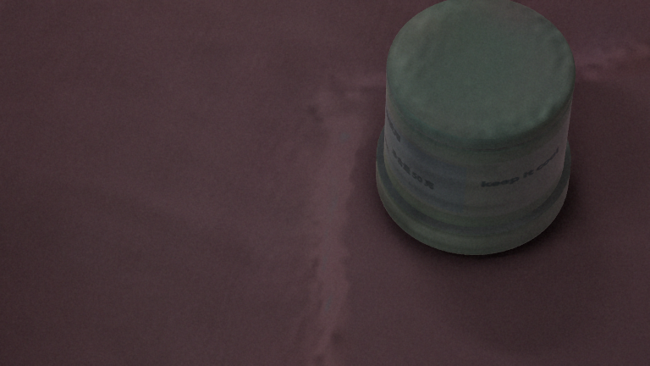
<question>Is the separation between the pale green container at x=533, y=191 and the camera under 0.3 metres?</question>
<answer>no</answer>
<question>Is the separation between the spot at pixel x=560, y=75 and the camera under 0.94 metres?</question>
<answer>yes</answer>
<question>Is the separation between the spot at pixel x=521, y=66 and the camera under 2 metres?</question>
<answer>yes</answer>
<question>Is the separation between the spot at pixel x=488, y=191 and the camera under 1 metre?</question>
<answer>yes</answer>
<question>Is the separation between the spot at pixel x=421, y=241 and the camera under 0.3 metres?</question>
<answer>no</answer>
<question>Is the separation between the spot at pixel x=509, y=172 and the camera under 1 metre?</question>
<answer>yes</answer>
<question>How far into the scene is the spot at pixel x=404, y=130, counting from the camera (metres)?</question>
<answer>0.645 metres</answer>
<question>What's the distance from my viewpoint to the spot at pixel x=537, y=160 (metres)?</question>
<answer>0.646 metres</answer>
